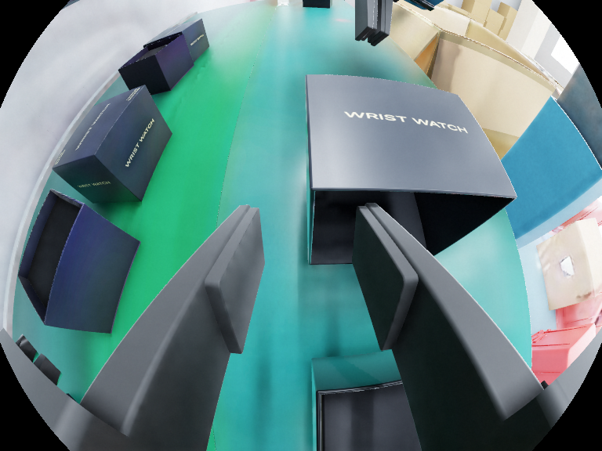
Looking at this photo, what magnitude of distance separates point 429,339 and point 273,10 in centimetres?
86.0

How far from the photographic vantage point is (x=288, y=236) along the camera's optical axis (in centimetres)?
15.7

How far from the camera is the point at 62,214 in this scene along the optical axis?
10.5 cm

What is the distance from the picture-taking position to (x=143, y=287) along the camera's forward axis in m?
0.14

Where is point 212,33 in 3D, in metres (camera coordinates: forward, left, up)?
(0.394, 0.230, 0.502)

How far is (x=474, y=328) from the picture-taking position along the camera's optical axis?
0.02m

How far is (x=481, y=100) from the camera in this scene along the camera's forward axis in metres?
0.33

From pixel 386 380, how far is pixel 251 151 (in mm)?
195

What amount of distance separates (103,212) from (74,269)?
113 millimetres

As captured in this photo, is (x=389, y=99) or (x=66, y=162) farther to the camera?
(x=66, y=162)

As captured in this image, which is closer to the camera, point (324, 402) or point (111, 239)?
point (324, 402)

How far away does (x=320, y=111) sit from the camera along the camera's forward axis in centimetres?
8.1

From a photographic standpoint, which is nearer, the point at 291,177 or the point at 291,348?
the point at 291,348

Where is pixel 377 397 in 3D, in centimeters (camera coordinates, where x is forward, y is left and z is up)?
(6.5, -3.0, -6.7)

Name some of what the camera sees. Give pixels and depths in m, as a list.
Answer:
- small closed cardboard box (549, 262): 0.744 m
- black box (420, 153): 0.071 m
- dark box (198, 40): 0.292 m

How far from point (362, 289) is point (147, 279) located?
164 millimetres

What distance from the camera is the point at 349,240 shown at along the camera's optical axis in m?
0.15

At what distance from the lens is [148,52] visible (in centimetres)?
24.4
